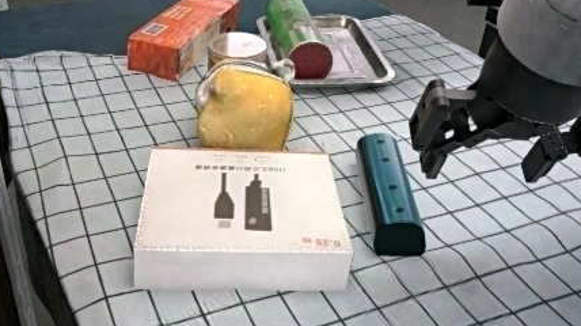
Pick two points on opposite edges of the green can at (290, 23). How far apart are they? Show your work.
Actual size ≈ 6.4 cm
Edges: (272, 31), (310, 15)
Size in pixels = √((310 − 272)² + (31 − 15)²) = 41 px
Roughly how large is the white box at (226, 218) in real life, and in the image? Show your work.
Actual size ≈ 19.8 cm
Edges: (138, 218), (344, 218)
Size in pixels = 344 − 138 = 206 px
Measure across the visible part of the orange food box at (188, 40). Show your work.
Actual size ≈ 10.1 cm
Edges: (162, 12), (203, 57)
Size in pixels = √((203 − 162)² + (57 − 12)²) = 61 px
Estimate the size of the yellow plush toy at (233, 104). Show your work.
Actual size ≈ 11.3 cm
Edges: (194, 104), (293, 104)
Size in pixels = 293 − 194 = 99 px
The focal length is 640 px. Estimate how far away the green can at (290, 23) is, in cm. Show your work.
Distance = focal length × actual size ÷ size in pixels = 640 × 6.4 ÷ 41 = 99.9 cm
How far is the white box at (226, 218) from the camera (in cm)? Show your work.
Distance = focal length × actual size ÷ size in pixels = 640 × 19.8 ÷ 206 = 61.5 cm
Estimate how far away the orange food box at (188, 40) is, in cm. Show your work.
Distance = focal length × actual size ÷ size in pixels = 640 × 10.1 ÷ 61 = 106.0 cm
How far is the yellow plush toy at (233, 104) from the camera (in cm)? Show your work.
Distance = focal length × actual size ÷ size in pixels = 640 × 11.3 ÷ 99 = 73.1 cm
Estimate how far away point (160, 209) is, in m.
0.617
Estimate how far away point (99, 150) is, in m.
0.779
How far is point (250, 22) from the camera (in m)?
1.141
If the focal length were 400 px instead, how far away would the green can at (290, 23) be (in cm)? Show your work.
Distance = focal length × actual size ÷ size in pixels = 400 × 6.4 ÷ 41 = 62.4 cm
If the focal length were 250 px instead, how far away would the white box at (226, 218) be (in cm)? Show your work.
Distance = focal length × actual size ÷ size in pixels = 250 × 19.8 ÷ 206 = 24.0 cm
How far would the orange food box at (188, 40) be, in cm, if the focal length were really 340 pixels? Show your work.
Distance = focal length × actual size ÷ size in pixels = 340 × 10.1 ÷ 61 = 56.3 cm
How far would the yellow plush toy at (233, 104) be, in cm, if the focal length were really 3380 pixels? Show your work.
Distance = focal length × actual size ÷ size in pixels = 3380 × 11.3 ÷ 99 = 385.8 cm
